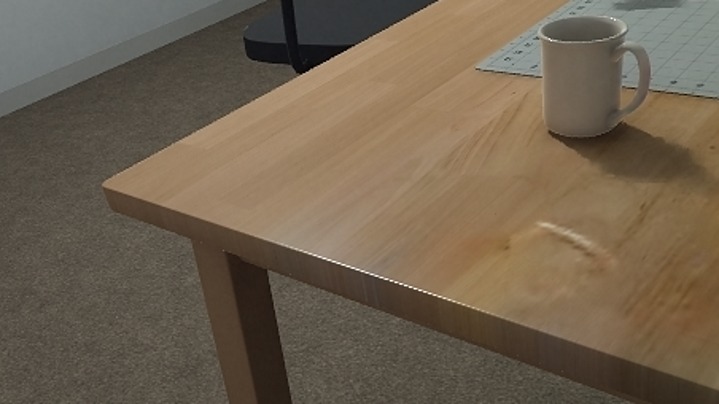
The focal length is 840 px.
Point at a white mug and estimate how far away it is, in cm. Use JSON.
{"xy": [571, 45], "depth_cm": 73.9}
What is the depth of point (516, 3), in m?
1.180
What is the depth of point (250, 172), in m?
0.827
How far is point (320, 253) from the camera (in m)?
0.676
